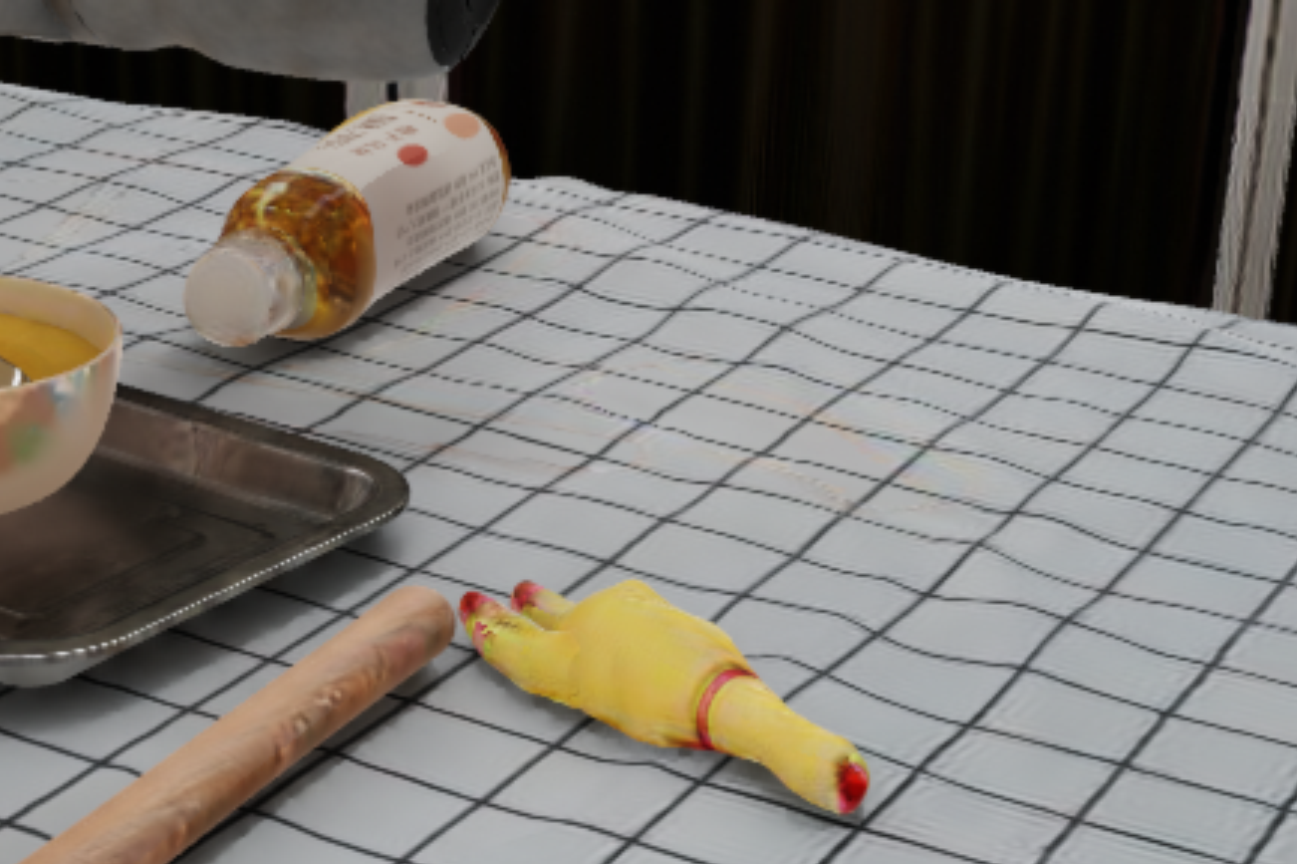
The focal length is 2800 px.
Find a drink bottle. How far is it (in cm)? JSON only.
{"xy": [357, 249], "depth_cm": 103.1}
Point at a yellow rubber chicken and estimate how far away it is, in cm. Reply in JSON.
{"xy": [632, 665], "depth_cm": 77.1}
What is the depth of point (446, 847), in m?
0.719
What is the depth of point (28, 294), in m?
0.920
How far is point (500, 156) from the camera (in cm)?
113.8
